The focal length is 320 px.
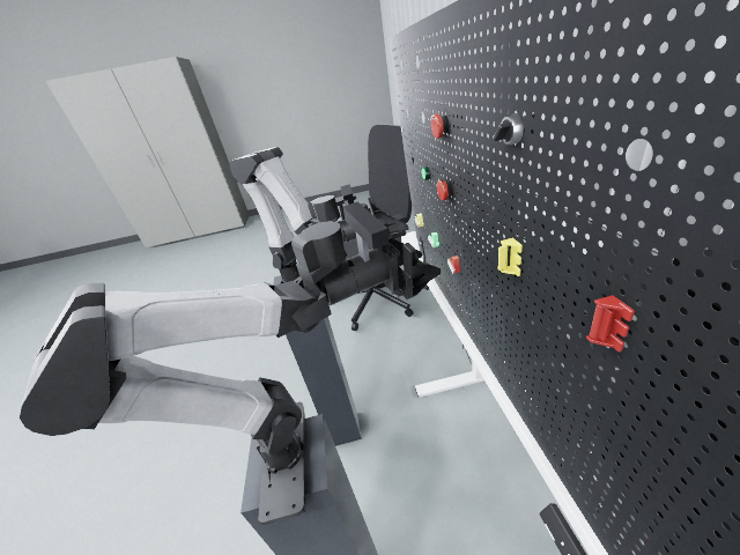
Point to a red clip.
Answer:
(601, 322)

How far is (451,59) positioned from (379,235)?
11.16 inches

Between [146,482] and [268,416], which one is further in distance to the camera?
[146,482]

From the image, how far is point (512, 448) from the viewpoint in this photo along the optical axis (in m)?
1.336

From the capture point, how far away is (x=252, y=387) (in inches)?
19.01

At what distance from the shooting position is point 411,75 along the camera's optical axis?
0.665 m

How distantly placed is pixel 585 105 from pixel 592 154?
0.128ft

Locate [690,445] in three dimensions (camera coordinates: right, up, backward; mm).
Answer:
(248, -130, -251)

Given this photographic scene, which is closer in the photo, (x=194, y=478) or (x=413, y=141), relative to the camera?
(x=413, y=141)

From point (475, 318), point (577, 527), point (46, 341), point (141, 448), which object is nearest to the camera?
point (46, 341)

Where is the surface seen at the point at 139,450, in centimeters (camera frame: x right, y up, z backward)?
(-115.0, -86.2, -161.7)

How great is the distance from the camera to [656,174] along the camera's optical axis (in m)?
0.223

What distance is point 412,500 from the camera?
1.237 meters

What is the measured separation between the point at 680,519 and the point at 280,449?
1.530 feet

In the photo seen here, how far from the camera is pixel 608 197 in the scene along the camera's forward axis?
0.874 ft

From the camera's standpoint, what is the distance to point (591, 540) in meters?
0.414

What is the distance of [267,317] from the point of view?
1.374ft

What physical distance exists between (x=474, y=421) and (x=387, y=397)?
42.3 cm
